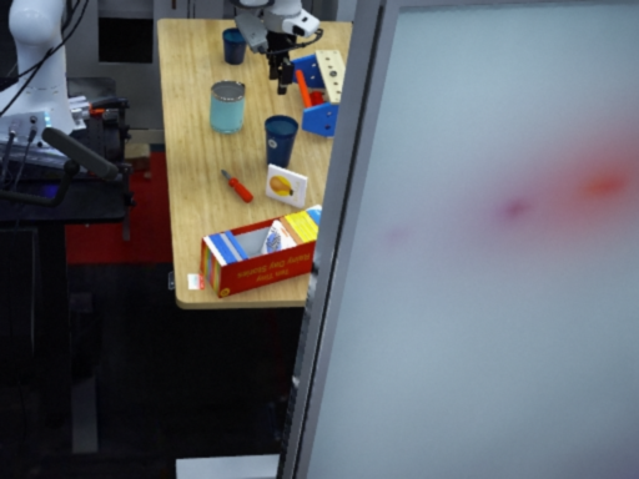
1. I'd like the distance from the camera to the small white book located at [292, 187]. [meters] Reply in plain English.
The estimated depth of the small white book located at [292, 187] from the camera is 2.76 meters.
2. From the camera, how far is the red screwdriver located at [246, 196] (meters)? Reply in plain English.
The range from the camera to the red screwdriver located at [246, 196] is 2.77 meters.
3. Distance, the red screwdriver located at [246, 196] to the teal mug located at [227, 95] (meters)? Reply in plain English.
Measured in 3D, the distance from the red screwdriver located at [246, 196] to the teal mug located at [227, 95] is 0.37 meters.
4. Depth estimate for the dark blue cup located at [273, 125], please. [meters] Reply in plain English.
From the lens, the dark blue cup located at [273, 125] is about 2.88 meters away.
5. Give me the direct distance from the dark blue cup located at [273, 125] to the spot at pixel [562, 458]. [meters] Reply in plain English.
Taking depth into account, the dark blue cup located at [273, 125] and the spot at pixel [562, 458] are 1.11 meters apart.
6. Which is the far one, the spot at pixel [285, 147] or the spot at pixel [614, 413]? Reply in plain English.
Between the spot at pixel [285, 147] and the spot at pixel [614, 413], the more distant from the lens is the spot at pixel [285, 147].
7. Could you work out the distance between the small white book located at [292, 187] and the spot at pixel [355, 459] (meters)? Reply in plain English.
In the real scene, the small white book located at [292, 187] and the spot at pixel [355, 459] are separated by 0.84 meters, point to point.
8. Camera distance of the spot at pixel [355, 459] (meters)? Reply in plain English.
The spot at pixel [355, 459] lies at roughly 2.12 meters from the camera.
